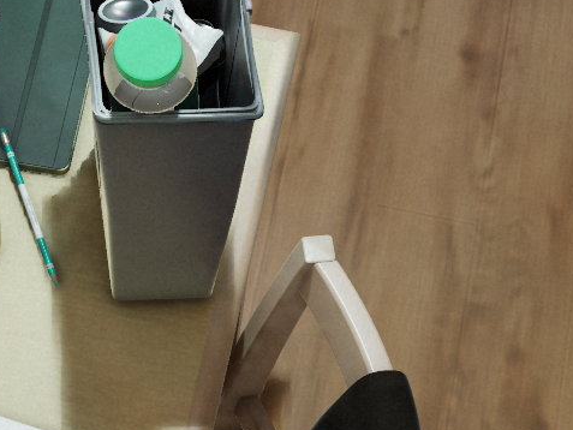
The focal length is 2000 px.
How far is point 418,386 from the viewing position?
112.41 inches

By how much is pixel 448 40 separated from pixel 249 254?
1153 millimetres

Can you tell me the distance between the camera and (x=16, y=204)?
2087 mm

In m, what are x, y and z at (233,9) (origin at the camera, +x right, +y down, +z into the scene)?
(-0.049, -0.191, 1.848)

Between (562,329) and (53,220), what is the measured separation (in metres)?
1.071

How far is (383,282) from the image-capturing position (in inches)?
115.48

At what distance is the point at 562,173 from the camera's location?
3054 mm

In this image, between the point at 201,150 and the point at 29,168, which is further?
the point at 29,168

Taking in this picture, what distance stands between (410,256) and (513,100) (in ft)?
1.088

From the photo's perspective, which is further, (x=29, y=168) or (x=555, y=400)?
(x=555, y=400)

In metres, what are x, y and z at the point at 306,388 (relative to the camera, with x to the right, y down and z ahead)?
(0.029, 0.246, 2.838)

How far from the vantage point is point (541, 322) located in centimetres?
292.3

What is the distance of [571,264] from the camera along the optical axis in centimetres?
297.6

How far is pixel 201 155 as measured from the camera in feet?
5.901

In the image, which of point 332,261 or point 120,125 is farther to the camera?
point 332,261

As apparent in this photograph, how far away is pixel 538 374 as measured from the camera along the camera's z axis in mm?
2881

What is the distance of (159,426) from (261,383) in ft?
0.826
